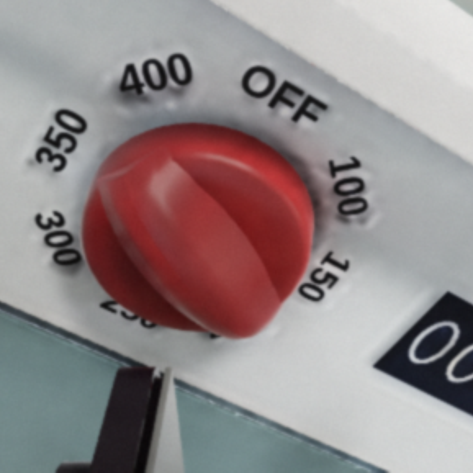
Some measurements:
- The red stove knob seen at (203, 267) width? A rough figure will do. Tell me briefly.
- Somewhere near 4 centimetres.
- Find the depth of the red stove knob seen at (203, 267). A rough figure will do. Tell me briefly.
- Somewhere near 10 centimetres.
